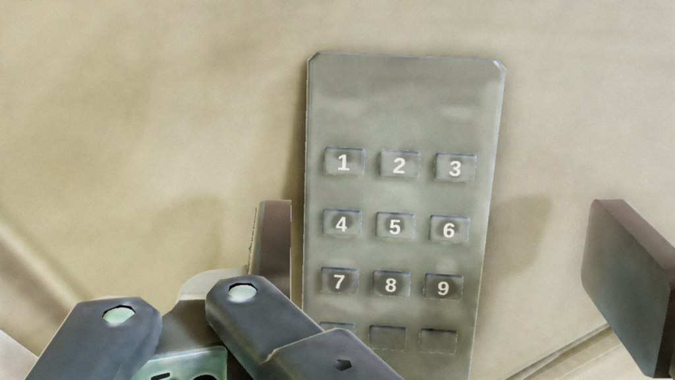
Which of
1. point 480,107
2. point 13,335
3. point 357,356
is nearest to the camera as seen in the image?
point 357,356

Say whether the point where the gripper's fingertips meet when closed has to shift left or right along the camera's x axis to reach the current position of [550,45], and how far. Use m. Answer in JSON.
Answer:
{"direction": "right", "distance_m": 0.023}

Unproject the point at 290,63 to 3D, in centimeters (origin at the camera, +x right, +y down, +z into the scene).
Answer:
(-1.1, -2.8, 16.9)

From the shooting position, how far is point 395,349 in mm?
189

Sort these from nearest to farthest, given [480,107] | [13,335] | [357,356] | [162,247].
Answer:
[357,356] < [480,107] < [162,247] < [13,335]

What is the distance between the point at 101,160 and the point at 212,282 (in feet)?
0.232

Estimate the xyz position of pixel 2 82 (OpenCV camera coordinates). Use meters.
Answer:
(-0.081, -0.026, 0.184)

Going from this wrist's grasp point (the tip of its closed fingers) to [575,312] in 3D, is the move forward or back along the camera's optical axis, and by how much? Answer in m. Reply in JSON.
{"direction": "forward", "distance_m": 0.025}

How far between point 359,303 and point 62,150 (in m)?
0.083

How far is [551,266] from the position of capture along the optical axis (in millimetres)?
192

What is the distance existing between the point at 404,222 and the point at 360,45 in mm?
42

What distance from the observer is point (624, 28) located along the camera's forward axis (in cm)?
16.1

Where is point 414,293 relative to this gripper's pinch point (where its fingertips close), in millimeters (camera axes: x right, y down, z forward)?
(-4, 17, 9)

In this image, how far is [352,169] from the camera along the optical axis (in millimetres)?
172

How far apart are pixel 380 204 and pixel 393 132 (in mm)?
17

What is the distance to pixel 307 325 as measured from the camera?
11.1cm

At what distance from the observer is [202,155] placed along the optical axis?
18.4cm

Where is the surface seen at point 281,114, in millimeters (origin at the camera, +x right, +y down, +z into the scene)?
(-13, -18, 175)

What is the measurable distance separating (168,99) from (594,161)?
101 millimetres

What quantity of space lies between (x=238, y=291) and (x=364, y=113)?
63mm

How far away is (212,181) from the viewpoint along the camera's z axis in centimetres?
18.7

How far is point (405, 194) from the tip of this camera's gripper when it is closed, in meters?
0.010

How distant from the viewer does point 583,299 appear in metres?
0.197

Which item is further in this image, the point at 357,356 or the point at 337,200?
the point at 337,200

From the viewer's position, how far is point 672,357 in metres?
0.136

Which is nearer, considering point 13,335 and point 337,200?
point 337,200

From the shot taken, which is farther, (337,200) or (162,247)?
(162,247)
